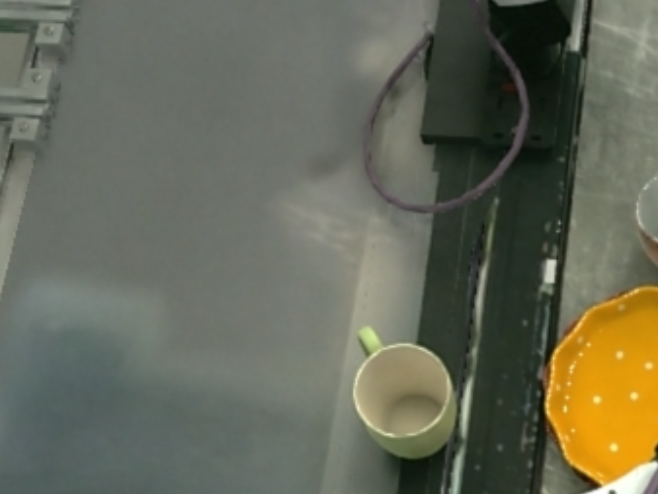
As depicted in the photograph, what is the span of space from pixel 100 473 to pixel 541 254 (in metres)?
0.45

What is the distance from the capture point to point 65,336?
4.722 ft

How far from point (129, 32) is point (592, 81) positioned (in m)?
0.48

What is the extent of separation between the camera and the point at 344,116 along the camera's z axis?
1.47m

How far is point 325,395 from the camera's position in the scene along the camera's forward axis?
4.449 feet

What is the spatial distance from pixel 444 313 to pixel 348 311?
9.0 centimetres

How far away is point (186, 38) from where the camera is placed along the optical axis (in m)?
1.55

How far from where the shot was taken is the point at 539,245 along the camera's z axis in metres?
1.38

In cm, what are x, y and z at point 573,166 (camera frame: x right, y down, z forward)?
(23.1, -7.6, 141.7)

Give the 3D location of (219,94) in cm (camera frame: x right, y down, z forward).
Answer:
(-11.0, -15.3, 151.2)

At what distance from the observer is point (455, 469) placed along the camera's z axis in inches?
51.37

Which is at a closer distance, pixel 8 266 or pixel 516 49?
pixel 516 49

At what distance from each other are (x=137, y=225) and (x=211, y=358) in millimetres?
165

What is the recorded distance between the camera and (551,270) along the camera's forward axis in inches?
53.63

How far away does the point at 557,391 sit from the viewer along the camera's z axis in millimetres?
1284

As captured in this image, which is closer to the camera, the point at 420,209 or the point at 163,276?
the point at 420,209

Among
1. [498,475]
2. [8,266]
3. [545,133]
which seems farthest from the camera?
[8,266]
